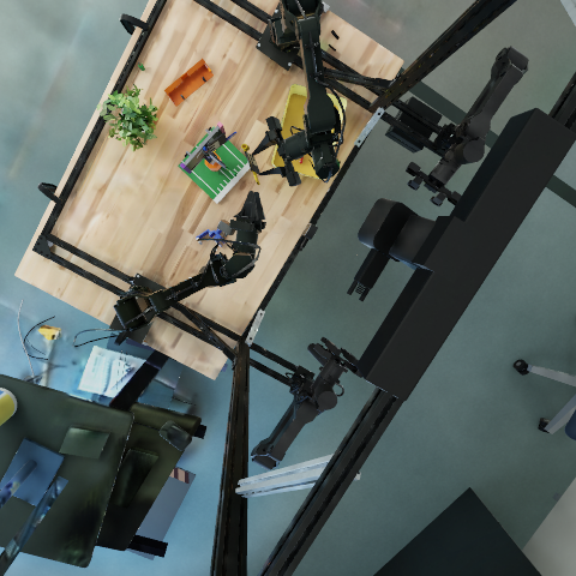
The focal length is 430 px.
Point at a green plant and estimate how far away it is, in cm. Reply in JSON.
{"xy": [130, 117], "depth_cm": 120.4}
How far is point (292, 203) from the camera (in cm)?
140.5
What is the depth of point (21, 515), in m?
1.411
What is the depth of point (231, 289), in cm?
144.5
